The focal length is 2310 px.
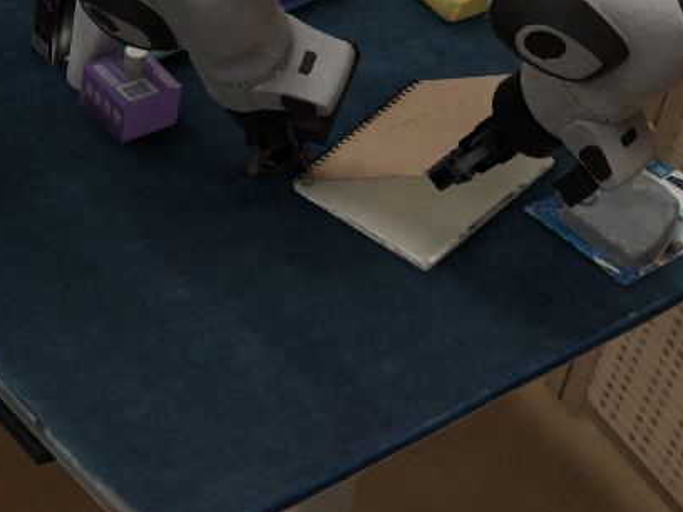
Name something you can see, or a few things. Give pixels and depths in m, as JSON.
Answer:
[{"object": "purple pack", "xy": [99, 92], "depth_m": 2.103}]

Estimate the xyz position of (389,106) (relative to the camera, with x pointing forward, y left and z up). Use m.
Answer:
(2.192, -0.045, 0.142)

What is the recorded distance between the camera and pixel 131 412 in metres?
1.863

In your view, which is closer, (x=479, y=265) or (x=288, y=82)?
(x=288, y=82)

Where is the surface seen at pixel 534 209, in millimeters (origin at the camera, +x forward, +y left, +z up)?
(2126, -178, 42)

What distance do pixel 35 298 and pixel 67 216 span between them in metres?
0.109

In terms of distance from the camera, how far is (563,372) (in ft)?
9.868

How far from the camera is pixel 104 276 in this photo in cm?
197.4

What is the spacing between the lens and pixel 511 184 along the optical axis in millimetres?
2145

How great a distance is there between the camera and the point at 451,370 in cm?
196.2

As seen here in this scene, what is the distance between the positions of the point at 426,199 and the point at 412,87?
15.8cm

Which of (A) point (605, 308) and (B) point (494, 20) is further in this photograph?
(A) point (605, 308)

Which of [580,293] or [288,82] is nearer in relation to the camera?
[288,82]

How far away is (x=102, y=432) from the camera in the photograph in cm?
184.2

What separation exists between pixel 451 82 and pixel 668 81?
0.448 meters

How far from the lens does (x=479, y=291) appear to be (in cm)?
204.1

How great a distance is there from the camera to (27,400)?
1853 mm

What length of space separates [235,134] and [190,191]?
3.79 inches
